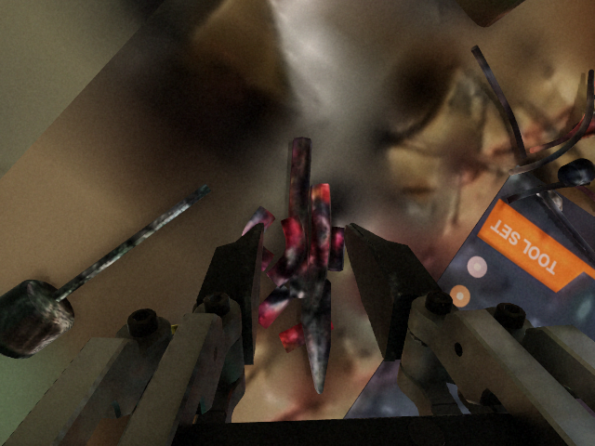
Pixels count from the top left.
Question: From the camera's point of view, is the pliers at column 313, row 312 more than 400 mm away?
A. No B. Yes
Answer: A. No

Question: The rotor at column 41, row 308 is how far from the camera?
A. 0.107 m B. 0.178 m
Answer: B. 0.178 m

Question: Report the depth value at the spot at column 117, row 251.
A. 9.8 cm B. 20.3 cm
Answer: B. 20.3 cm

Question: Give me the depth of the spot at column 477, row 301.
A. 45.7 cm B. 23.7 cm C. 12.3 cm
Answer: B. 23.7 cm

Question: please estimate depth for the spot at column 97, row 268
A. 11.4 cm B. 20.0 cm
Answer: B. 20.0 cm

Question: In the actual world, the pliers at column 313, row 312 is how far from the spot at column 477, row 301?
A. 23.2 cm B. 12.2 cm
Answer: B. 12.2 cm

